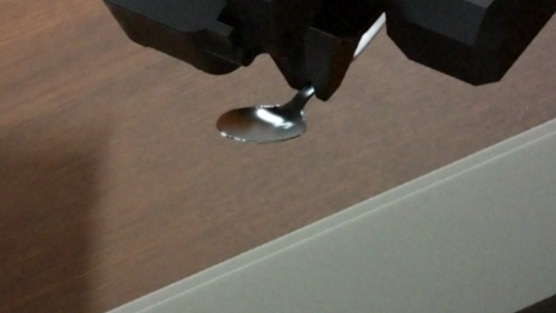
Determine whether pixel (504,155) or the small silver spoon near (276,118) is closer to the camera.
pixel (504,155)

Pixel (489,53) — depth (cm)? Digits only.
99.7

Pixel (73,2) — depth (cm)? Digits only.
125.6

Pixel (344,266) is how far from the camera (cm)? Digits only.
66.3

